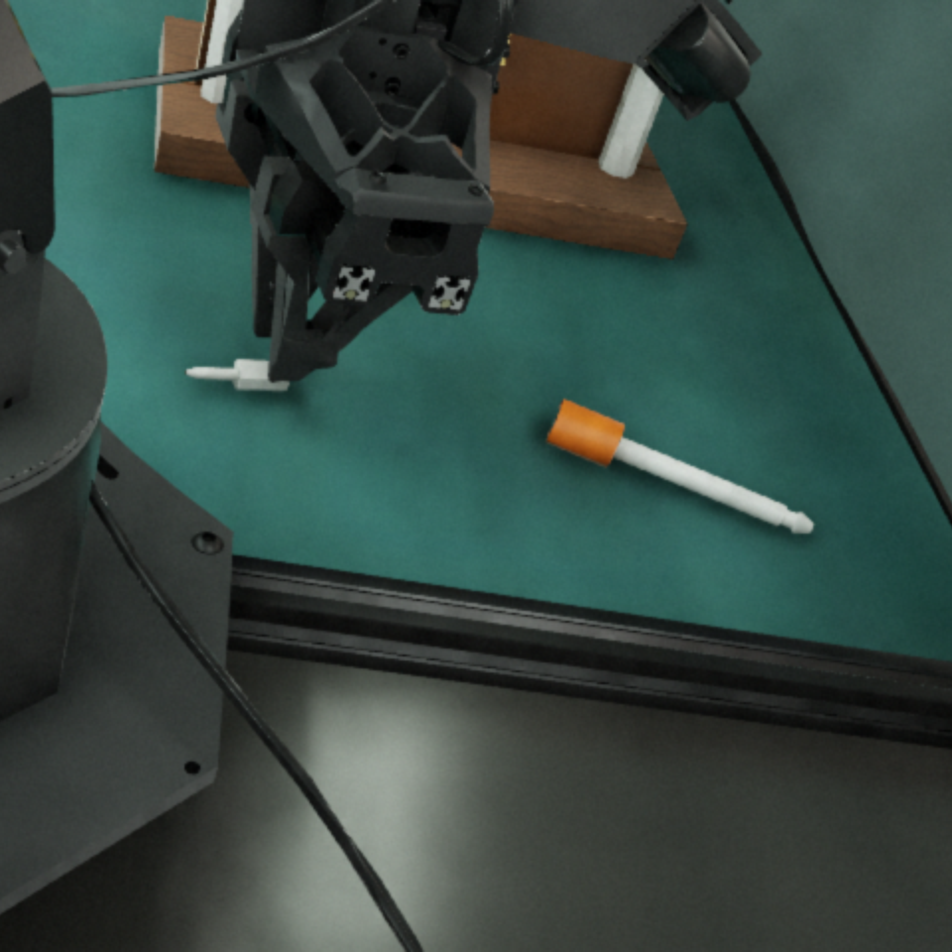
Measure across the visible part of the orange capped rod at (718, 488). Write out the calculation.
True size: about 10.1 cm
Opposite edges: (553, 420), (812, 528)
Apparent size = sqrt((812 - 553)^2 + (528 - 420)^2) = 281 px
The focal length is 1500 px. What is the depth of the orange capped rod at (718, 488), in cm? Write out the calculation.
Depth = focal length * true size / apparent size = 1500 * 10.1 / 281 = 53.9 cm
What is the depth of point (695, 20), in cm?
44.6
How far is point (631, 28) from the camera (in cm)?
45.0
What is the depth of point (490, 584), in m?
0.474
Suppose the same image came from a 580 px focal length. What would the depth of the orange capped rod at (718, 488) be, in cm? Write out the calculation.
Depth = focal length * true size / apparent size = 580 * 10.1 / 281 = 20.8 cm
